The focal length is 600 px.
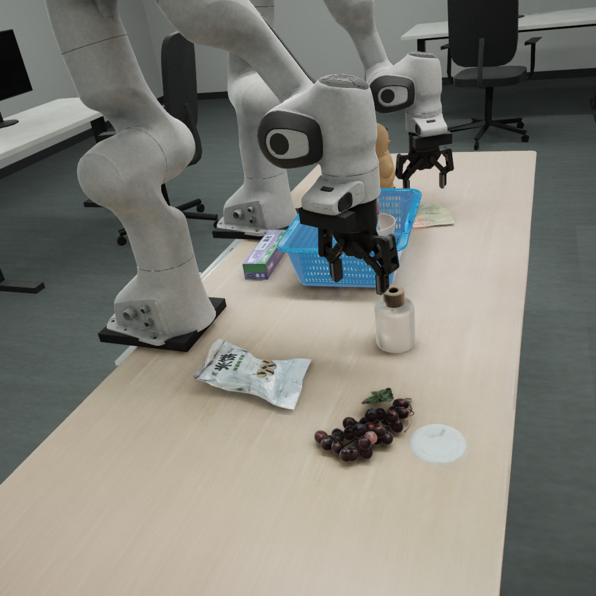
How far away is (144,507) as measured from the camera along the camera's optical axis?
2.664 feet

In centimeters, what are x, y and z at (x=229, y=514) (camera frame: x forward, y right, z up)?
(78.4, -9.1, -28.5)

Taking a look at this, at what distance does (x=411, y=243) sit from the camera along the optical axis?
4.676 ft

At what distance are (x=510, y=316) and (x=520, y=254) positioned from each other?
0.264 meters

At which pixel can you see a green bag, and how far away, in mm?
(429,213), 1523 mm

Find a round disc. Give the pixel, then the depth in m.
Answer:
(430,440), 0.852 m

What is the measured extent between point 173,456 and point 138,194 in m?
0.427

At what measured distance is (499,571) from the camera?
26.26 inches

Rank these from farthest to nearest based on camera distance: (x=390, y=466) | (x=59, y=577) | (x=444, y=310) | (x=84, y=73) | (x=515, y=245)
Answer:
(x=515, y=245), (x=444, y=310), (x=84, y=73), (x=390, y=466), (x=59, y=577)

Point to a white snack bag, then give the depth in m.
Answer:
(231,365), 1.019 m

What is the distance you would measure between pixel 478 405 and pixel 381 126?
37.16 inches

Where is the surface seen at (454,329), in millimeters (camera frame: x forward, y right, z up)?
(1091, 286, -57)

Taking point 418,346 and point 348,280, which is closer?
point 418,346

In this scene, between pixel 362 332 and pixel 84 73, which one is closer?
pixel 84 73

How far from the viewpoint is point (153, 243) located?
106.7 cm

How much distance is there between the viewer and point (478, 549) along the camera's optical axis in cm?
69.5

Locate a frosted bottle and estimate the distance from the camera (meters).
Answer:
[393,331], 1.024 meters

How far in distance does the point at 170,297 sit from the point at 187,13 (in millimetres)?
498

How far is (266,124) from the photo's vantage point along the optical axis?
875 millimetres

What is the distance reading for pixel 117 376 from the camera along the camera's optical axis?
3.588 ft

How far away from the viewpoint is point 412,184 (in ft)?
5.828
